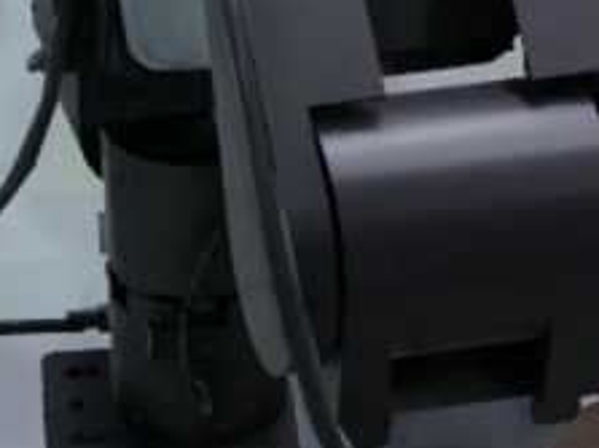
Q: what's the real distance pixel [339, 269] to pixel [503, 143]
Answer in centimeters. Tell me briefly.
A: Close to 4.8 centimetres.
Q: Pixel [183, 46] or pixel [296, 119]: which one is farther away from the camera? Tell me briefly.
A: pixel [183, 46]
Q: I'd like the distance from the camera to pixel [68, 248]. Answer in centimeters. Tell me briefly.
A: Maybe 145.2 centimetres.
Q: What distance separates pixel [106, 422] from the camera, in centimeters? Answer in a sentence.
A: It's roughly 113.9 centimetres from the lens.
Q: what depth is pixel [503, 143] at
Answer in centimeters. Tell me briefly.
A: 81.6 centimetres or so.
